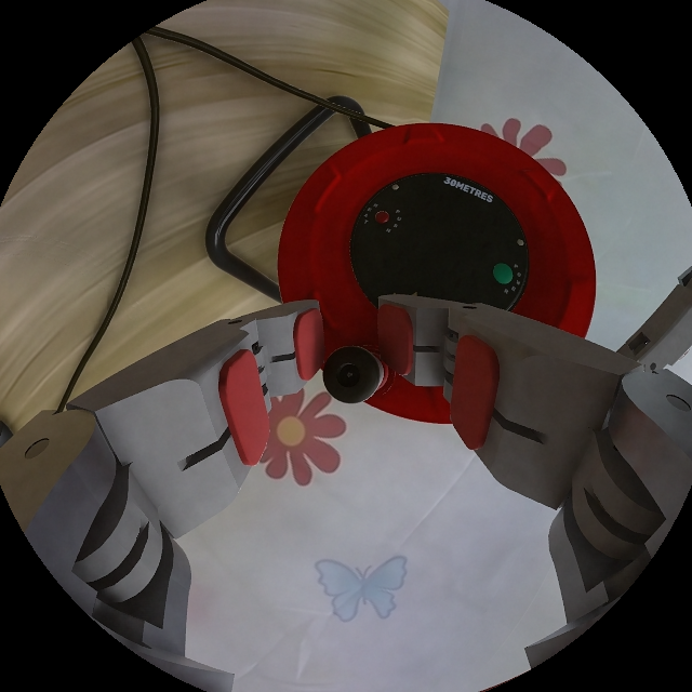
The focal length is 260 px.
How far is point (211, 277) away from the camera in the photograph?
0.757ft

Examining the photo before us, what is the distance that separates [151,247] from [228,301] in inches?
4.63

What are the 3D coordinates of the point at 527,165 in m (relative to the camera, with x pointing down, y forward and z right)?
(-0.142, 0.131, 0.143)

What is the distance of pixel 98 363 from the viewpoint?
164 mm

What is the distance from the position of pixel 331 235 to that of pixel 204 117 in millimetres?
146

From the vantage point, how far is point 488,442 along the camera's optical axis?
0.06m

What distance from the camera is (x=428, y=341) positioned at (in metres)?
0.10

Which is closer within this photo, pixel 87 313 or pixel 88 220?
pixel 88 220

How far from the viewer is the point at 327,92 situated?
169mm

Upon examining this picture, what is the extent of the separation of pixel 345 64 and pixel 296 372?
0.31 m

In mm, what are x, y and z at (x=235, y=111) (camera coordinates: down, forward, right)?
(-188, 132, -89)

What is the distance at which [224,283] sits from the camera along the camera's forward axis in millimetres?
250

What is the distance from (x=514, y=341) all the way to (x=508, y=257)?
0.443 feet

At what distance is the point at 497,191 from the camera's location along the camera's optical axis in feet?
0.49

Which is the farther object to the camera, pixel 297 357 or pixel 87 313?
pixel 87 313

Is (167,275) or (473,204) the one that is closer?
(473,204)

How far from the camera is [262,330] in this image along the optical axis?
0.10 metres
